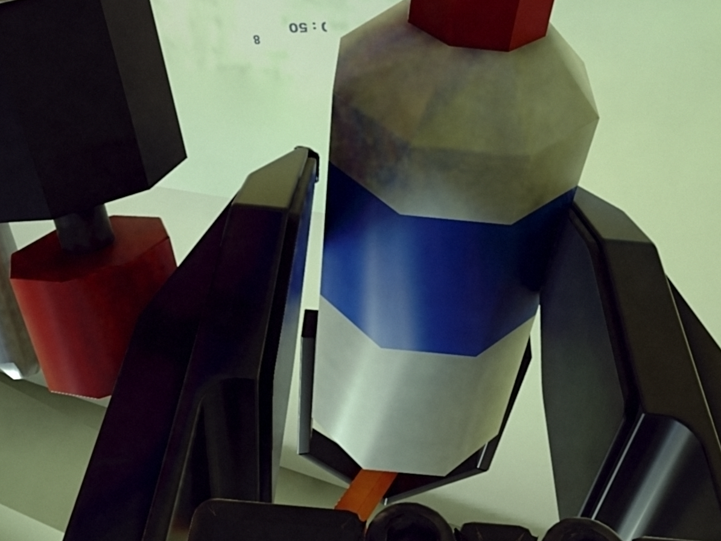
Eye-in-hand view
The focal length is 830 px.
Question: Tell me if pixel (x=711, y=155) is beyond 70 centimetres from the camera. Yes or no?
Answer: Yes

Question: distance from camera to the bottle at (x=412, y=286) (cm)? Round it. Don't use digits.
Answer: Eleven centimetres

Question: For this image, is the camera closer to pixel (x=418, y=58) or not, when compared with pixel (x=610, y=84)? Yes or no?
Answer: Yes

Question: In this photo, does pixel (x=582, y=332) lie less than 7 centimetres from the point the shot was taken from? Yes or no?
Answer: No

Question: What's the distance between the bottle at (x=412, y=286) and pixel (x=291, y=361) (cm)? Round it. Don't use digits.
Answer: Two centimetres

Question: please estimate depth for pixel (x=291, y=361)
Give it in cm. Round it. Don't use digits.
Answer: Ten centimetres

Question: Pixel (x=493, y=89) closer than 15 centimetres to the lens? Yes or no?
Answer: Yes

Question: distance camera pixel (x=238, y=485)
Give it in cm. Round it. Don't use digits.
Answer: Nine centimetres

